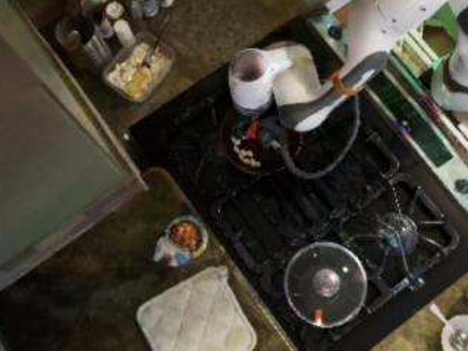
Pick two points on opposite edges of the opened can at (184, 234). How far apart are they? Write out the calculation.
Physical size ≈ 10.9 cm
Edges: (174, 265), (191, 216)
Size in the image = √((191 - 174)² + (265 - 216)²) = 52 px
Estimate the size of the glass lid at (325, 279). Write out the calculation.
Physical size ≈ 19.1 cm
Edges: (325, 242), (325, 327)
Size in the image = 327 - 242 = 85 px
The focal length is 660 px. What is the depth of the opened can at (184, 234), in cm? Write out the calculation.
Depth = focal length · physical size / size in the image = 660 · 10.9 / 52 = 138.3 cm
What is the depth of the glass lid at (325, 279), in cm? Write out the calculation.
Depth = focal length · physical size / size in the image = 660 · 19.1 / 85 = 148.3 cm
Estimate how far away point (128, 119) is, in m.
1.715
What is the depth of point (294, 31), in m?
1.786
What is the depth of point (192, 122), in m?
1.707
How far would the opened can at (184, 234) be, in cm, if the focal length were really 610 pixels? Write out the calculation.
Depth = focal length · physical size / size in the image = 610 · 10.9 / 52 = 127.9 cm
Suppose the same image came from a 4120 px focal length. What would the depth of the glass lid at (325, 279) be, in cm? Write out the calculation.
Depth = focal length · physical size / size in the image = 4120 · 19.1 / 85 = 925.8 cm
